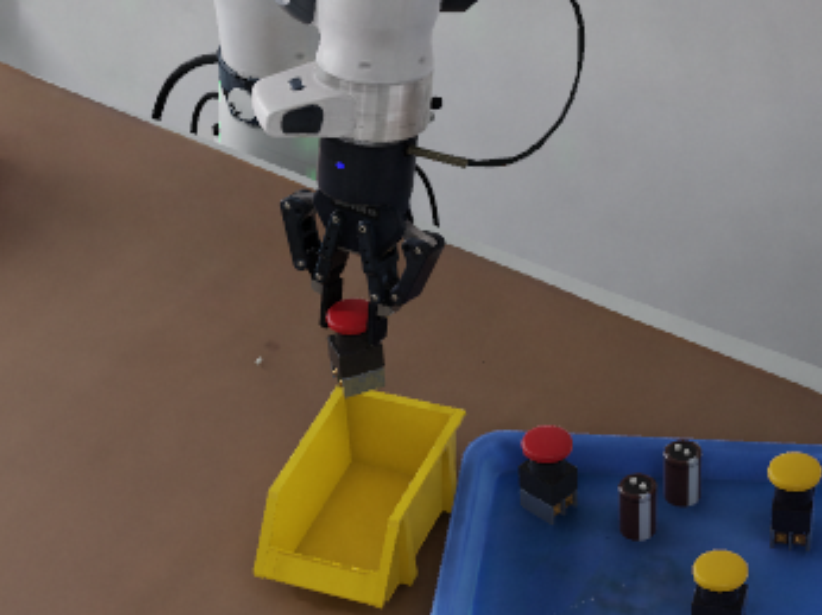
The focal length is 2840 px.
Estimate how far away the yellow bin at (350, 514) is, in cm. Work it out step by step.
Physical span ≈ 13.9 cm
Opposite edges: (280, 473), (439, 513)
Span in pixels = sqrt((439 - 280)^2 + (513 - 473)^2) = 164 px
Depth = focal length * physical span / span in pixels = 2840 * 13.9 / 164 = 240.7 cm
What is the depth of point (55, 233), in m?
2.660
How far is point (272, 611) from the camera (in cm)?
225.5
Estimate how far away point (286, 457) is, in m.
2.386
